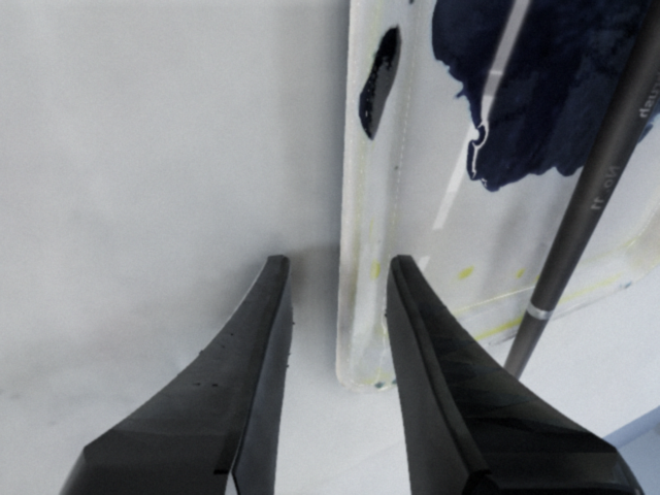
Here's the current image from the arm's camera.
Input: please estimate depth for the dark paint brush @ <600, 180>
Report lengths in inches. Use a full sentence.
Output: The scene depth at the dark paint brush @ <600, 180> is 5.2 in.
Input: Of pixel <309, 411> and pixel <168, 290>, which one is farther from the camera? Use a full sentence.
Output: Comparing how far pixel <168, 290> and pixel <309, 411> are from the camera, the farther is pixel <309, 411>.
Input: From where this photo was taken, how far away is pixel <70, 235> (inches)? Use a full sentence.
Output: From the lens, pixel <70, 235> is about 3.5 in away.
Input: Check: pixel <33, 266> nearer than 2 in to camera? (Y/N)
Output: N.
